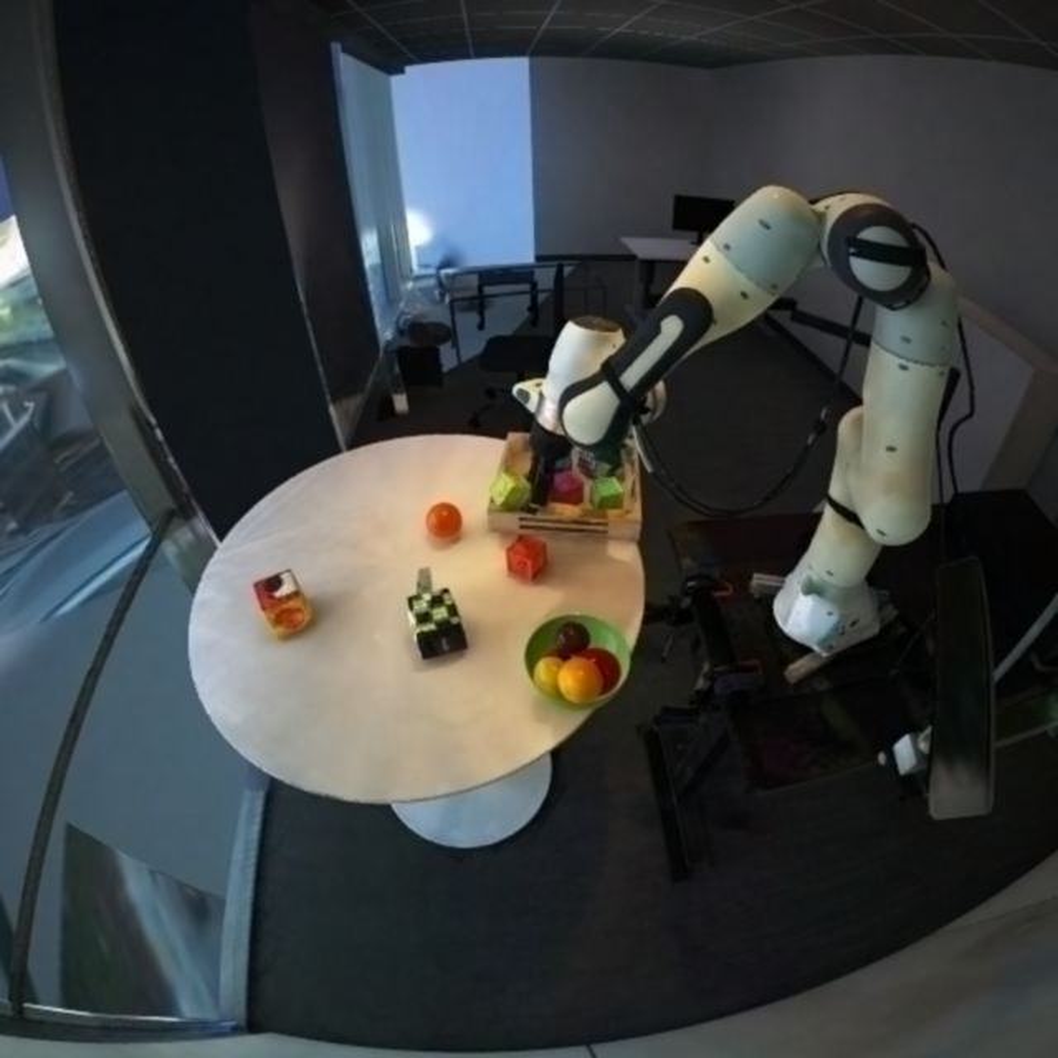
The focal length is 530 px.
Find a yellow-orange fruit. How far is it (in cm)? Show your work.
Position in the image: (574, 680)
Edge pixels: (558, 680), (603, 680)
Span in pixels = 603 - 558 = 45 px
Actual span ≈ 5.9 cm
Depth = focal length × actual span / span in pixels = 530 × 5.9 / 45 = 69.5 cm
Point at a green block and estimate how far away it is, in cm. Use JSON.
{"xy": [508, 493], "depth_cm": 99.5}
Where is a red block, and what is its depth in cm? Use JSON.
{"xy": [523, 564], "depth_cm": 93.4}
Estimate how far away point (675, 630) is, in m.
1.030
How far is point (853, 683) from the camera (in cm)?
79.3
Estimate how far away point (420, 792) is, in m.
0.669
